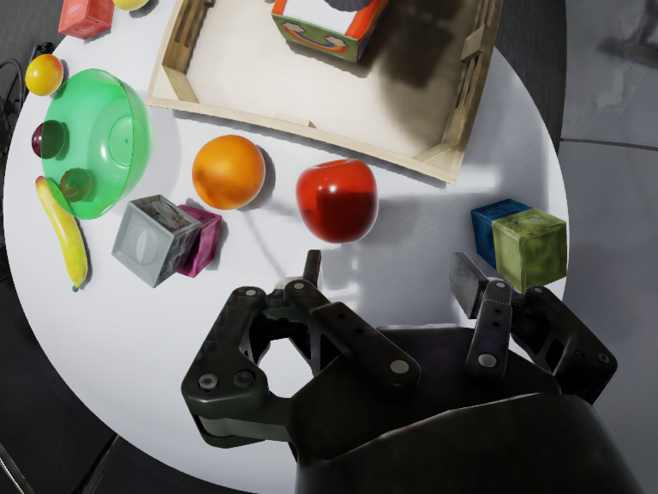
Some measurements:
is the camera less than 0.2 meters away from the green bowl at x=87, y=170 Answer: No
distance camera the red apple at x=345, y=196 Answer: 0.233 meters
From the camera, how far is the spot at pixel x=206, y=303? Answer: 0.354 meters
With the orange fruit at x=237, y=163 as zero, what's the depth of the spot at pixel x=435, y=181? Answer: 0.063 meters
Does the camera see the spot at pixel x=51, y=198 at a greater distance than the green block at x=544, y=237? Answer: Yes
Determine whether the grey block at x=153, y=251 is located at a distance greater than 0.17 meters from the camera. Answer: Yes
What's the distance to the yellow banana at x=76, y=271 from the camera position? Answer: 0.315 meters
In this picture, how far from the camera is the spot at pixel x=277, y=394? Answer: 0.403 meters
